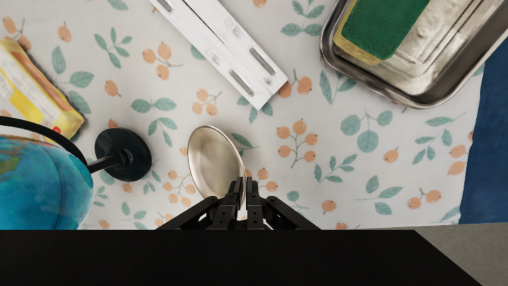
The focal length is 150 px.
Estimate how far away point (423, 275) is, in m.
0.024
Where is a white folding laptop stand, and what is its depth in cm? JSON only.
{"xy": [237, 55], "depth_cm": 20.5}
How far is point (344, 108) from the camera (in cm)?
22.7
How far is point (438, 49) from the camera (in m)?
0.193
